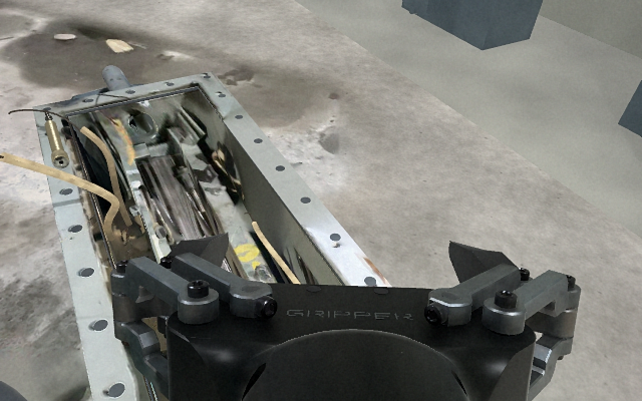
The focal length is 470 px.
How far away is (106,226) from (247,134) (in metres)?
0.260

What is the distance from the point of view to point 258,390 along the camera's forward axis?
0.085 meters

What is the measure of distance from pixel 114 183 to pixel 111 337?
36.3 centimetres

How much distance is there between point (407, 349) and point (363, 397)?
19mm

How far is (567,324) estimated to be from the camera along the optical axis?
0.149 m

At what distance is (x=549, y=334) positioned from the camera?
0.498 ft

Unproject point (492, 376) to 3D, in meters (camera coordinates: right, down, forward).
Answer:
(0.038, 0.039, 0.105)

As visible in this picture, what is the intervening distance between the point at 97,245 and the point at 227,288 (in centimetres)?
52.9

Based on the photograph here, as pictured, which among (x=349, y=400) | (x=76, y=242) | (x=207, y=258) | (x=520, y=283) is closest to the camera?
(x=349, y=400)

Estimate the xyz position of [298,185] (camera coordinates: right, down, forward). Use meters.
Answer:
(-0.033, -0.021, 0.693)

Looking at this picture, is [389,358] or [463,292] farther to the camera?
[463,292]

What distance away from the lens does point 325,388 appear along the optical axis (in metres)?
0.074

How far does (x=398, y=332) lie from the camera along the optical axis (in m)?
0.116

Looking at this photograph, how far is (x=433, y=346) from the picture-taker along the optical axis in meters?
0.110

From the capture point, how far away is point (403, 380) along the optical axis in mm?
77

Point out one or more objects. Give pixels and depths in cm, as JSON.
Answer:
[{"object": "beige bent tube", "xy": [17, 162], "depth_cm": 52.1}, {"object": "brass stud", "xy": [54, 136], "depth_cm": 72.3}, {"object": "grey rectangular metal housing", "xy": [314, 215], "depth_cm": 64.8}]

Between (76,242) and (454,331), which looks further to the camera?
(76,242)

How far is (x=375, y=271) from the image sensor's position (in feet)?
1.897
